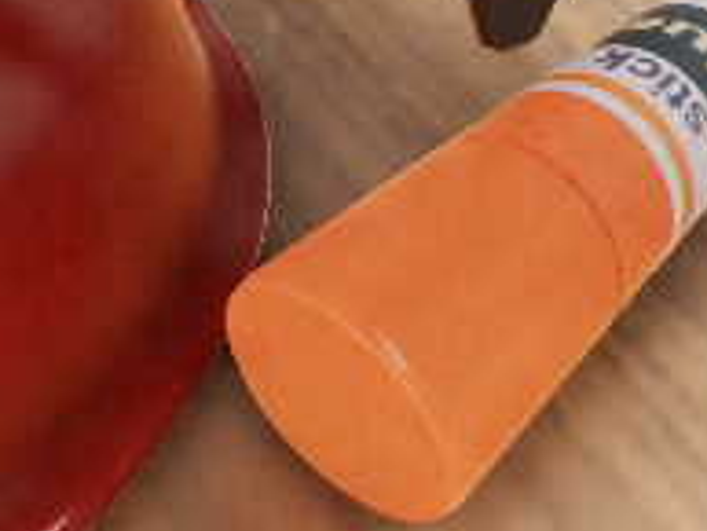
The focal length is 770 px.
I'm checking: the point at (397, 346) further than 0.023 m from the camera? -> yes
From this vantage point, how far off is the orange glue stick located at (694, 75)? -> around 0.082 m
please estimate depth for the point at (628, 400) -> around 0.083 m
Roughly how far is the point at (188, 258) from the orange glue stick located at (694, 75) in the actual scene? -> around 0.060 m
